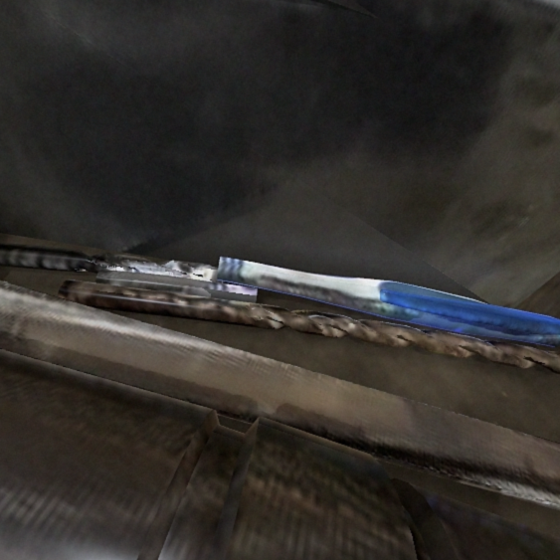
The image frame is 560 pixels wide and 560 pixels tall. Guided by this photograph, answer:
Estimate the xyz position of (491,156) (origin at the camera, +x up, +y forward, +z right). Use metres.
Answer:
(0.032, 0.071, 0.056)

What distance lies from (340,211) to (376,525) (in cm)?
7.4

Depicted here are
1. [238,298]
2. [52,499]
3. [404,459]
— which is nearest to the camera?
[52,499]

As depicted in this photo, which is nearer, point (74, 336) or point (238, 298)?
point (74, 336)

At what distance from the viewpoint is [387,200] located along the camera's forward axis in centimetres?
7.9

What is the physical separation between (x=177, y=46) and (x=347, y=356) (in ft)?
0.290

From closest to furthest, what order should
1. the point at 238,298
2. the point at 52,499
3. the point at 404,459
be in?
the point at 52,499 < the point at 404,459 < the point at 238,298

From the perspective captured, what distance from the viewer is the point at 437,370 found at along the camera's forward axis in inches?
3.06

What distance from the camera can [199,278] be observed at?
8.3cm

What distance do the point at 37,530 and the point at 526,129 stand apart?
11.2cm

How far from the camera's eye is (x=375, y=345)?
0.080m

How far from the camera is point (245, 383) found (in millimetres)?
55

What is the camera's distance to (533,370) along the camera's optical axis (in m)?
0.086

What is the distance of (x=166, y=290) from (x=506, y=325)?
106 mm

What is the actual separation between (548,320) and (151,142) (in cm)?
13.3

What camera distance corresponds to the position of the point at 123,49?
5.7 cm

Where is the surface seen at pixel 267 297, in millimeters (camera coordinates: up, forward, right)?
(-7, 88, -5)

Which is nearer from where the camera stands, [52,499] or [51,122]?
[52,499]

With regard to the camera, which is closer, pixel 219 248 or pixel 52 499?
pixel 52 499

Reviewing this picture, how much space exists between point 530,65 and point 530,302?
0.083m

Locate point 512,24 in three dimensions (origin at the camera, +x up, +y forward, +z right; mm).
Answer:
(51, 56, 47)

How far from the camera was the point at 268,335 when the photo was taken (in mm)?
75

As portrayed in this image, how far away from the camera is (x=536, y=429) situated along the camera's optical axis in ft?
0.225
